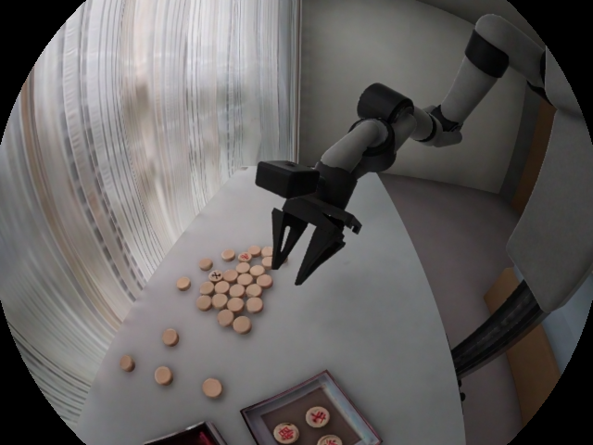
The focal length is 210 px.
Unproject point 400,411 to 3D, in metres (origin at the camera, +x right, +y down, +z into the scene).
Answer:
(0.129, 0.233, 0.163)

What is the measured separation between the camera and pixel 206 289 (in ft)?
1.021

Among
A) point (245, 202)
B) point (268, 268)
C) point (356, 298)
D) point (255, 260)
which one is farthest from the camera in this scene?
point (245, 202)

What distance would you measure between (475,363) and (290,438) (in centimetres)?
56.7

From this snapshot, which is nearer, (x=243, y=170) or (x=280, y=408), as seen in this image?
(x=280, y=408)

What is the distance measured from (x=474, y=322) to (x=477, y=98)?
1314mm

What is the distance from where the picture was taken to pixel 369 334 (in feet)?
0.864

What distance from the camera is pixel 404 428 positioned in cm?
14.2

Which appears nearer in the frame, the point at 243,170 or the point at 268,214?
the point at 268,214

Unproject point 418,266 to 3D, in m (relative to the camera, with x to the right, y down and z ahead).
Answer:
(0.245, 0.089, 0.370)

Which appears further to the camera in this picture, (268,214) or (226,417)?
(268,214)

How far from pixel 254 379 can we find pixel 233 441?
90 mm

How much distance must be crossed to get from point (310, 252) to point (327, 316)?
130mm

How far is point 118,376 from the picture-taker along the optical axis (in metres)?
0.166

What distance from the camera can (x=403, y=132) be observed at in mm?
216

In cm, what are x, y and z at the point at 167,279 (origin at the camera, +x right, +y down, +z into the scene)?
(-24.0, 10.6, 33.2)

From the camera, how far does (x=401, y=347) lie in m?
0.240

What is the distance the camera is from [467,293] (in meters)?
1.070

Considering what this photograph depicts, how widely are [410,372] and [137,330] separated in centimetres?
41.0

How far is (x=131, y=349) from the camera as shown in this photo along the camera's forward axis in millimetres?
208

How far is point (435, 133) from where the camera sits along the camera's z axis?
326 mm

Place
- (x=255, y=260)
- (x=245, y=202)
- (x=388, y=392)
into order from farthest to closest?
(x=245, y=202) > (x=255, y=260) > (x=388, y=392)

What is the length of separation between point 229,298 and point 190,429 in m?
0.213
